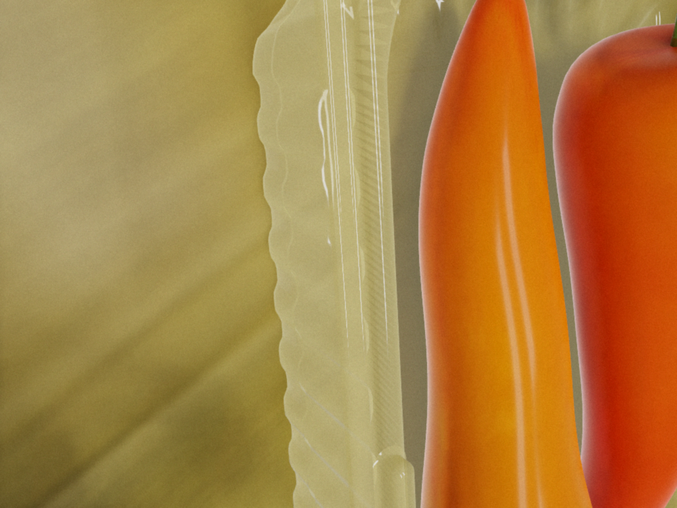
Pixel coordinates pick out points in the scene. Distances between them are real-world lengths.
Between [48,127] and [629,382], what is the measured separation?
12.8 cm

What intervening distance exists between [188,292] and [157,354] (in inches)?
0.49

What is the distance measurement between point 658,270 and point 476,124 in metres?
0.05

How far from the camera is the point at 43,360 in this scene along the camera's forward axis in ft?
0.42

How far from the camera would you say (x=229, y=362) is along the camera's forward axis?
0.15m

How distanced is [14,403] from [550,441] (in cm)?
9.6

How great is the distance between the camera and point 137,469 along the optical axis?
0.14 metres

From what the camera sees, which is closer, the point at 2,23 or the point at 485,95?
the point at 2,23

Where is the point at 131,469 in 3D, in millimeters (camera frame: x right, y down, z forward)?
(-38, 40, 140)

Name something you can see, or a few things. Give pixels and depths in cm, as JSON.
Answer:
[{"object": "orange carrot", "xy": [471, 333], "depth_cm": 14.2}]

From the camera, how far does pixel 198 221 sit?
0.14m

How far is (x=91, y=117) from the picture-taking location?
0.12 metres

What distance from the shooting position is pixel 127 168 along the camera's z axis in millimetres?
128

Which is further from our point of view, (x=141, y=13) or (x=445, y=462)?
(x=445, y=462)

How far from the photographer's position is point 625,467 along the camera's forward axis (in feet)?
0.58

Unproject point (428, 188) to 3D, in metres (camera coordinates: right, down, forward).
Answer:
(0.017, -0.013, 0.146)

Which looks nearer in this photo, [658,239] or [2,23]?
[2,23]

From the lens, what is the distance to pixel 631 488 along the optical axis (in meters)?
0.18
